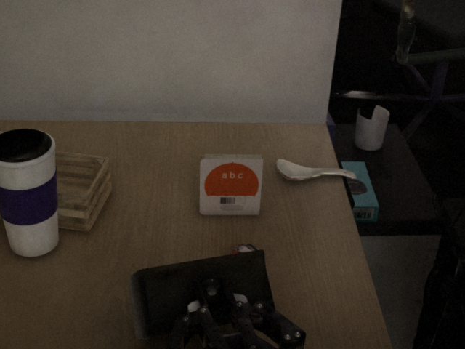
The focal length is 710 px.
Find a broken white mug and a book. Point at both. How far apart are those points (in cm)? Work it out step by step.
Broken white mug: pixel (365, 139), depth ≈ 162.3 cm
Book: pixel (219, 173), depth ≈ 102.7 cm
Difference across the image ≈ 35.3 cm
Depth difference = 162.3 - 102.7 = 59.6 cm
Total distance = √(difference across the image² + depth difference²) = √(35.3² + 59.6²) = 69.3 cm
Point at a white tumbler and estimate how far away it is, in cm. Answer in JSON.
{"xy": [38, 229], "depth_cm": 95.5}
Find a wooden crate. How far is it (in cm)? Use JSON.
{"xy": [82, 195], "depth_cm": 100.3}
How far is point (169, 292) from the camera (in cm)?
71.2
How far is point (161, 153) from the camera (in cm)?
121.2
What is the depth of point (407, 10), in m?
1.06
